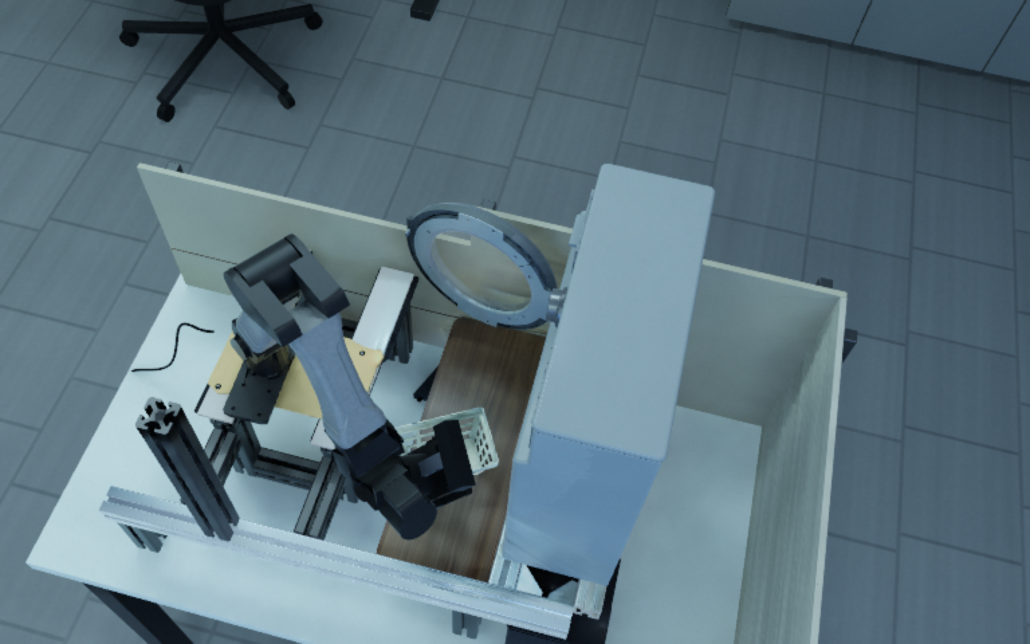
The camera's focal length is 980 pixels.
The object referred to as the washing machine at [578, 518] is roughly 0.56 m long.
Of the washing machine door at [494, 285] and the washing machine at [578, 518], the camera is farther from the washing machine door.
